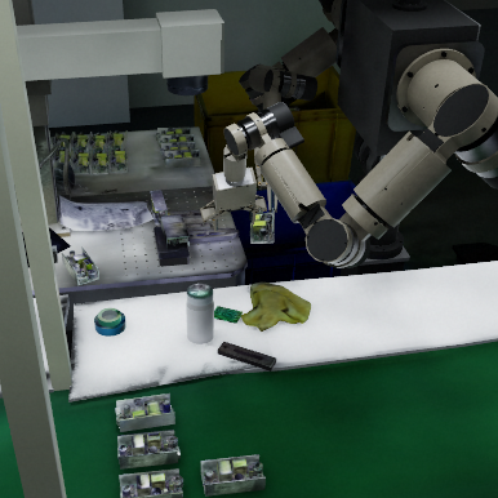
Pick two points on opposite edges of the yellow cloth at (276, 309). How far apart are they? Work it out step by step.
Actual span ≈ 12.9 cm
Opposite edges: (251, 302), (308, 319)
Span in pixels = √((308 - 251)² + (319 - 302)²) = 59 px
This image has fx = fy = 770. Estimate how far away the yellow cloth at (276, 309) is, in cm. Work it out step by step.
Depth = focal length × actual span / span in pixels = 770 × 12.9 / 59 = 168.4 cm
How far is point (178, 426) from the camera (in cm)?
139.7
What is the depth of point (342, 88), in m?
1.808
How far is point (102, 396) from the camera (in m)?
1.462
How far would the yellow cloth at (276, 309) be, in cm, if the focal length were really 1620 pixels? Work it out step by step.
Depth = focal length × actual span / span in pixels = 1620 × 12.9 / 59 = 354.2 cm
